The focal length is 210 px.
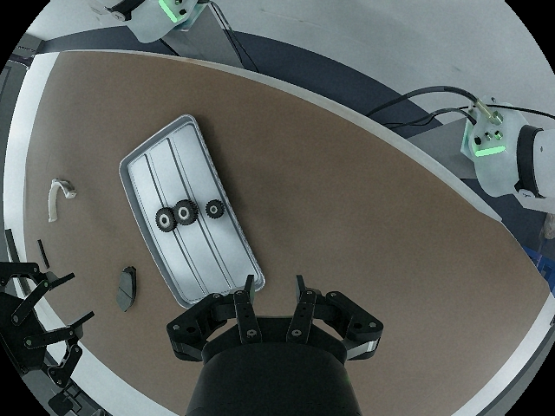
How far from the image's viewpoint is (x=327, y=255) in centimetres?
24.5

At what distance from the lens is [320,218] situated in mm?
240

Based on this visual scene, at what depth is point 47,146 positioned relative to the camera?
0.944 feet

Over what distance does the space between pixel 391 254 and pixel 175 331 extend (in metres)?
0.24

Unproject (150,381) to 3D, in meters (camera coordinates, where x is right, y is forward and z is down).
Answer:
(-0.317, 0.334, 0.434)

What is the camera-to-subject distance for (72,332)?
12.0 centimetres

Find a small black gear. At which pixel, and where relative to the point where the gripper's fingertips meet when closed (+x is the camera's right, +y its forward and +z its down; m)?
(218, 205), offset (-0.065, 0.032, -0.077)

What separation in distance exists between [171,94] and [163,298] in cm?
30.6

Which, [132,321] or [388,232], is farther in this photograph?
[132,321]

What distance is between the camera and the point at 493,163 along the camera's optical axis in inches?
9.11

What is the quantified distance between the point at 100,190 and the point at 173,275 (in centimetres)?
19.9

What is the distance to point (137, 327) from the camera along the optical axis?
11.94 inches

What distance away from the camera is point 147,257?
10.84 inches

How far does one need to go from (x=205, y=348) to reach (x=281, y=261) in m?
0.16

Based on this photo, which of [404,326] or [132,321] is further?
[132,321]

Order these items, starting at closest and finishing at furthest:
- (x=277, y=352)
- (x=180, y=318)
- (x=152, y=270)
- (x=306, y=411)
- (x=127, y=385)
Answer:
(x=306, y=411) → (x=277, y=352) → (x=180, y=318) → (x=152, y=270) → (x=127, y=385)

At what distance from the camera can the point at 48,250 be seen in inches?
12.87

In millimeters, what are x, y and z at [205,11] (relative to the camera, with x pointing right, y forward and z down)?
(-185, 354, -502)
